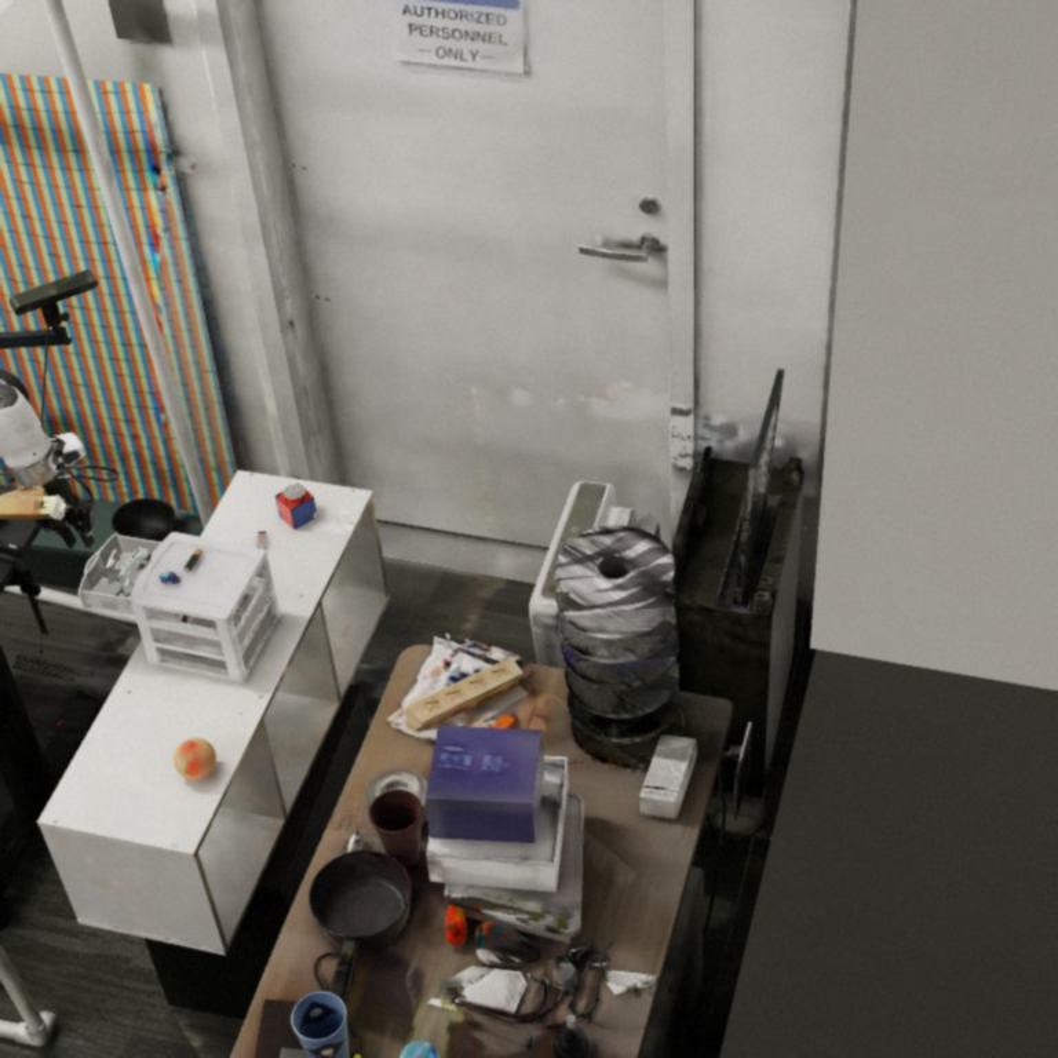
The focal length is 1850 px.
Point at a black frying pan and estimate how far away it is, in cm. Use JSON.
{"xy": [368, 919], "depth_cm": 309.0}
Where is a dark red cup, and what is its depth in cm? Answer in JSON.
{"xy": [394, 812], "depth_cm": 314.5}
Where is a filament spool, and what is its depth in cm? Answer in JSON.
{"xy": [619, 595], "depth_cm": 303.2}
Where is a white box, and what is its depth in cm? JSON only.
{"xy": [542, 872], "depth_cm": 299.7}
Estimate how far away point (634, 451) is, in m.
4.367
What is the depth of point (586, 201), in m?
3.899
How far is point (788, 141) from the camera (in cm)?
351.2
